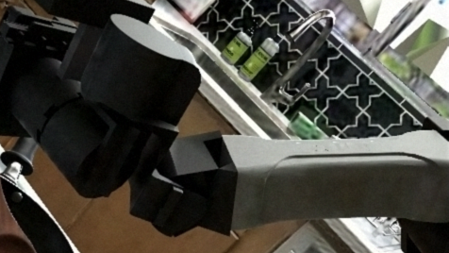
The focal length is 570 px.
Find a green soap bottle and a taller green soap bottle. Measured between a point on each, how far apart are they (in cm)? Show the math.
Green soap bottle: pixel (242, 38), depth ≈ 221.6 cm
Taller green soap bottle: pixel (246, 69), depth ≈ 220.8 cm
Gap in the image plane ≈ 12.3 cm
Depth gap = 221.6 - 220.8 = 0.8 cm
Straight-line distance = sqrt(gap in the image plane^2 + depth gap^2) = sqrt(12.3^2 + 0.8^2) = 12.3 cm
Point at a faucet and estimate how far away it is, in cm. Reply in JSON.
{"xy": [275, 88], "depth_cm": 215.8}
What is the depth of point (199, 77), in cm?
37.8
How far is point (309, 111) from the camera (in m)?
2.199
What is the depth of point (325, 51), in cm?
216.1
